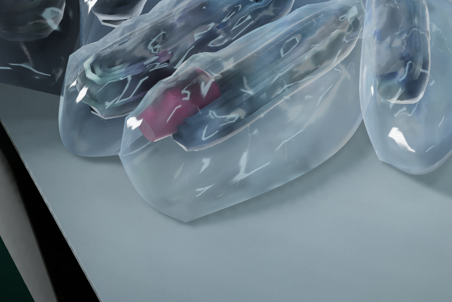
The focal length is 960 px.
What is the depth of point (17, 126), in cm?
54.1
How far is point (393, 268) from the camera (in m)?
0.463
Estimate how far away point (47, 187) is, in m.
0.509
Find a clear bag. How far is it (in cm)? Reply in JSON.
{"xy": [283, 115], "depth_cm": 50.9}
